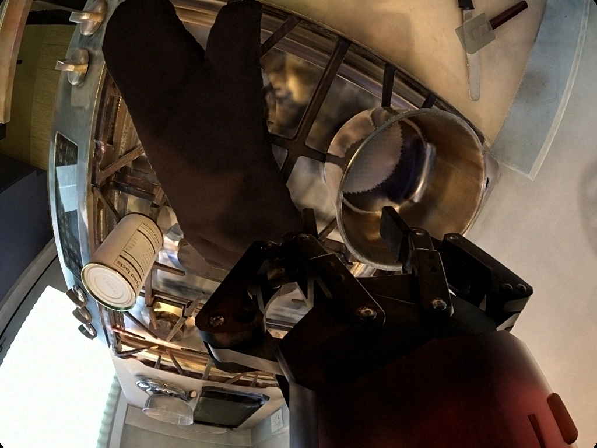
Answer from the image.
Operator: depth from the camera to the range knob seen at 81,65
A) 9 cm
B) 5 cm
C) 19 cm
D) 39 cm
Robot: C
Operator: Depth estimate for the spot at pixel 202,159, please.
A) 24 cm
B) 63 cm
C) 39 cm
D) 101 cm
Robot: A
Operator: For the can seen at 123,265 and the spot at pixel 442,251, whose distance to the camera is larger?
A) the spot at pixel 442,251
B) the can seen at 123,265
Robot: B
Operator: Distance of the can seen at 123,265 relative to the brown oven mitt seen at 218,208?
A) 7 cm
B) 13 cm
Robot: B
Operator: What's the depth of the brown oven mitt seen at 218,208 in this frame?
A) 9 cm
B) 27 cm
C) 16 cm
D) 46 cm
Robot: B
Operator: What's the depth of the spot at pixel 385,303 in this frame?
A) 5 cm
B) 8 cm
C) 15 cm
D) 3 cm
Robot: B
